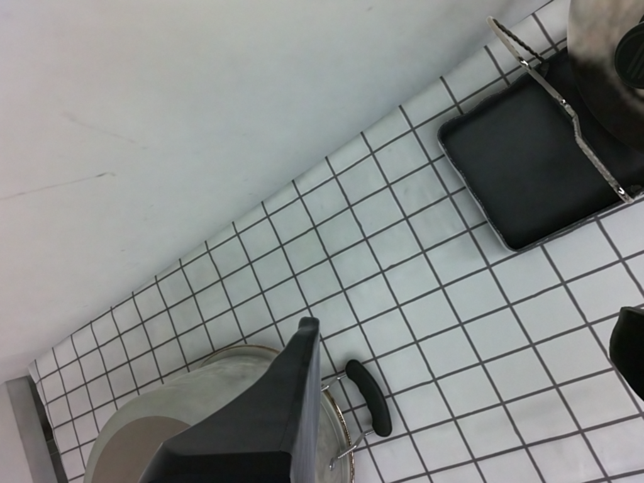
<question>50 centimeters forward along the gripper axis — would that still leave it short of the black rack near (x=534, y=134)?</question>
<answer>No.</answer>
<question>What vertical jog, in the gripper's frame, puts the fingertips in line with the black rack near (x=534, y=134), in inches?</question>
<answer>It's 2.4 inches up.</answer>
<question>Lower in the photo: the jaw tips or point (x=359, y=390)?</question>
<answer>In the photo, point (x=359, y=390) appears lower than the jaw tips.</answer>
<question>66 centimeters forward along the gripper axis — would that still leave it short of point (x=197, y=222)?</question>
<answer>No.</answer>
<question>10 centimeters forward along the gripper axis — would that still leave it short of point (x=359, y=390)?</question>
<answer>Yes.</answer>
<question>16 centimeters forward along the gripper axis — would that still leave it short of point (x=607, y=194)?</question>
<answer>Yes.</answer>
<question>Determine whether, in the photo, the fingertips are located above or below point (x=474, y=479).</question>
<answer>The fingertips appear above point (x=474, y=479) in the photo.</answer>
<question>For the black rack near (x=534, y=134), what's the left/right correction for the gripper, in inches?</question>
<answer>Close to 5.8 inches to the right.</answer>
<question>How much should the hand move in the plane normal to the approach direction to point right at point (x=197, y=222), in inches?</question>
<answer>The gripper should go 7.5 inches to the left and 1.4 inches down.</answer>
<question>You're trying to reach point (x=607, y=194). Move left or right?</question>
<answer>The answer is right.</answer>
